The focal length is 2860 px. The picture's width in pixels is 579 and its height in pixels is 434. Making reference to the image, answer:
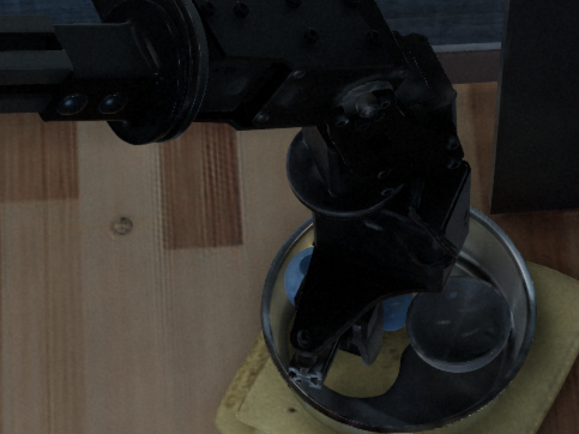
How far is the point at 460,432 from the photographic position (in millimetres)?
1011

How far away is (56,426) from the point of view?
1.027m

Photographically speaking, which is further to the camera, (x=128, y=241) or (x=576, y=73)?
(x=128, y=241)

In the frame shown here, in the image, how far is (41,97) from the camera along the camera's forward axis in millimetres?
793

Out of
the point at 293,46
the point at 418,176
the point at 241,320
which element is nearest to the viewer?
the point at 293,46

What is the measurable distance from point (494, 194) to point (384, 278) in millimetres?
115

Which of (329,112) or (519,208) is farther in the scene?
(519,208)

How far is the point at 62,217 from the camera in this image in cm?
106.9

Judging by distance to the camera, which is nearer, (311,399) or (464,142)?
(311,399)

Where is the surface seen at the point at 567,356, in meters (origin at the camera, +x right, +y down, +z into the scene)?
(0.100, 0.050, 1.031)

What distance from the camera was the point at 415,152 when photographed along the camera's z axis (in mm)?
891

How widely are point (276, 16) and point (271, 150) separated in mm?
248

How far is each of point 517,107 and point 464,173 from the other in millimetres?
83

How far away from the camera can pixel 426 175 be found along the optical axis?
918 millimetres

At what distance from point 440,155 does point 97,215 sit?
209mm

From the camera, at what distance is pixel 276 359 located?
1001 millimetres

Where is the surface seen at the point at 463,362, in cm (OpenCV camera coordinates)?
(6.0, 5.0, 98.4)

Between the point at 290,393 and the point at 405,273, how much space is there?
0.099 m

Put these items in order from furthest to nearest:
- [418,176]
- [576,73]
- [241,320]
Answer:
[241,320], [576,73], [418,176]

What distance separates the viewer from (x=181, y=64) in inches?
31.53

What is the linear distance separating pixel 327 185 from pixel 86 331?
16.9 centimetres

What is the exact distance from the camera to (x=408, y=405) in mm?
1022

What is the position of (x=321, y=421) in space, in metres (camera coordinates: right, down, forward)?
(0.011, 0.072, 1.011)
